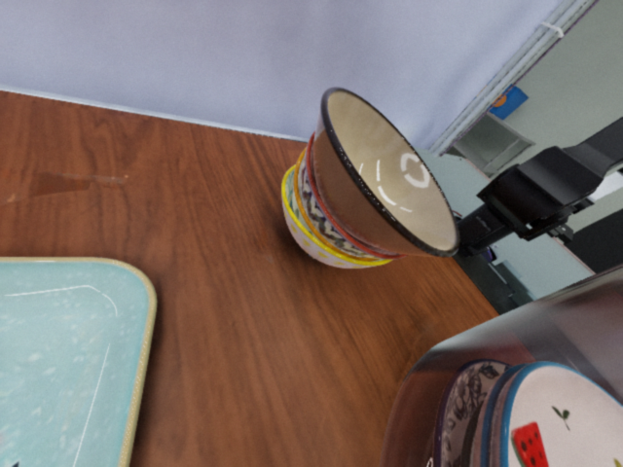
Of the spot at [459, 82] and the yellow rimmed bowl @ [318, 249], nearest the camera position is the yellow rimmed bowl @ [318, 249].
Seen from the camera, the spot at [49, 41] lies at a depth of 21.4 centimetres.
The spot at [141, 209] sits 17.4 centimetres from the camera.
Depth comparison of the spot at [341, 93] and the spot at [287, 1]: the farther is the spot at [287, 1].
Looking through the camera, the spot at [85, 158] is about 18.1 centimetres away.
The spot at [365, 67] appears at a camera distance of 36.3 centimetres.
